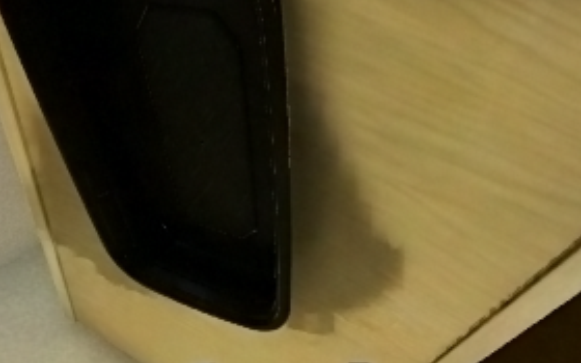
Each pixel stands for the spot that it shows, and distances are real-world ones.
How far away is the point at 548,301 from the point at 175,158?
22.7cm

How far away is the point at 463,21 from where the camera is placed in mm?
156

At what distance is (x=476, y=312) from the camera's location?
0.707 feet

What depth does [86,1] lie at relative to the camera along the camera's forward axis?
0.22m

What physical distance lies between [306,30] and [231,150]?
0.08 m

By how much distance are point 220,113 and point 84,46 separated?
8.2 centimetres

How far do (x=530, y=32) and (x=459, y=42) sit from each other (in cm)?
2.3

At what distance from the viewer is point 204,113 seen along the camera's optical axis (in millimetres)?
229

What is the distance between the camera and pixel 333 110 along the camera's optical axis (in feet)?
0.65

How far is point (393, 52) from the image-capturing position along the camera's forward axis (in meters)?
0.17

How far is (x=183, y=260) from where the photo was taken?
291 millimetres

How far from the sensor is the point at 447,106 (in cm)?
17.2

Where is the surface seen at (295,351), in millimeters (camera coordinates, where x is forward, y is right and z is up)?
(319, 5, -151)

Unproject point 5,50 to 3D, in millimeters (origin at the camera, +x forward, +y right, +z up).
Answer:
(286, -192, 82)

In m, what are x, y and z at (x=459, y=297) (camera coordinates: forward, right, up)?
(0.216, 0.097, -0.069)

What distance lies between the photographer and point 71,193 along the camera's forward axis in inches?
13.62
